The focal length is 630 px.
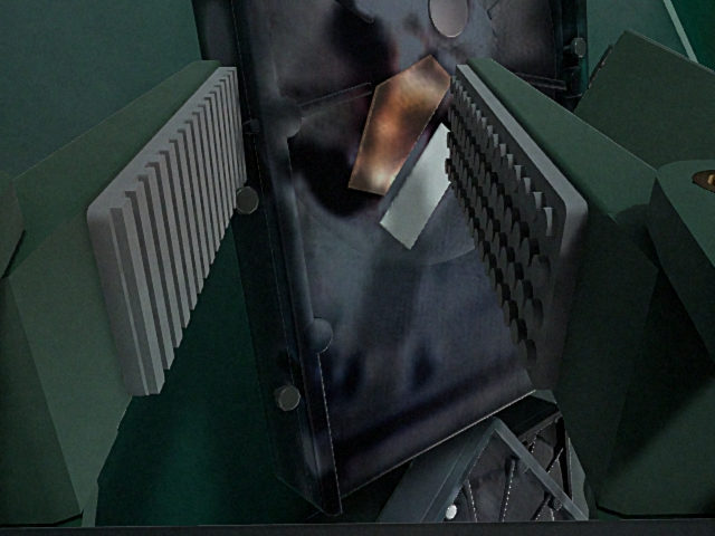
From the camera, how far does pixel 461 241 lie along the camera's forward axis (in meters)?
0.153

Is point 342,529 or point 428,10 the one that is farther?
point 428,10

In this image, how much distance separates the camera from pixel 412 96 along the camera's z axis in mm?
136

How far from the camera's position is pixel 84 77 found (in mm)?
175

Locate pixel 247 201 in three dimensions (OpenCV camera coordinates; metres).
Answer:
(-0.020, -0.012, 0.114)

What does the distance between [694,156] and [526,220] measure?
80mm

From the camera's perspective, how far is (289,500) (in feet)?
0.767

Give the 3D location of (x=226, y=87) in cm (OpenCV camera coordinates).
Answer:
(-2.2, -3.0, 10.5)

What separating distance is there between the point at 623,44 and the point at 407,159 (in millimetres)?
50

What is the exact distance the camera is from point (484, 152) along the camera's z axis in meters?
0.091

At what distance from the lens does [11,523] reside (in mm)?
54

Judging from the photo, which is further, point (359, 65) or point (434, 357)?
point (434, 357)

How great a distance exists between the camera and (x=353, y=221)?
133 millimetres

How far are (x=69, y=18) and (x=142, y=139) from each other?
124 mm

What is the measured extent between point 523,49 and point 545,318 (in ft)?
0.377

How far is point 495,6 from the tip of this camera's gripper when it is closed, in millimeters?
58

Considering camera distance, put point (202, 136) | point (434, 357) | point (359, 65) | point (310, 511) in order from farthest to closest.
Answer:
point (310, 511)
point (434, 357)
point (359, 65)
point (202, 136)

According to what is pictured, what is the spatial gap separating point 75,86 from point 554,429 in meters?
0.248

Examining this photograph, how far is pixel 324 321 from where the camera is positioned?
128 millimetres

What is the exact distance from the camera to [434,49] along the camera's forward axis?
139mm

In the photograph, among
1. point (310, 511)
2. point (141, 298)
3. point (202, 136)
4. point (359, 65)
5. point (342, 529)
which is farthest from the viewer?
point (310, 511)

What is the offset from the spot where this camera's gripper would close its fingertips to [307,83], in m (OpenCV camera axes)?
(-0.007, -0.009, 0.003)

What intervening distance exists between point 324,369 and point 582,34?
0.113 m

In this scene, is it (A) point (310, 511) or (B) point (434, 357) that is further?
(A) point (310, 511)

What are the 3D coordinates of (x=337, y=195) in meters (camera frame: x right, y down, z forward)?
(-0.004, -0.015, 0.130)

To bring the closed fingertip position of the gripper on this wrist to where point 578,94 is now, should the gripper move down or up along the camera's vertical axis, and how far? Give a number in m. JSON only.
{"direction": "up", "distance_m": 0.020}

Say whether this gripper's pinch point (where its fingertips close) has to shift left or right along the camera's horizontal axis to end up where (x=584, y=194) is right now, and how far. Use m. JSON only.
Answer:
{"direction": "right", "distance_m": 0.023}
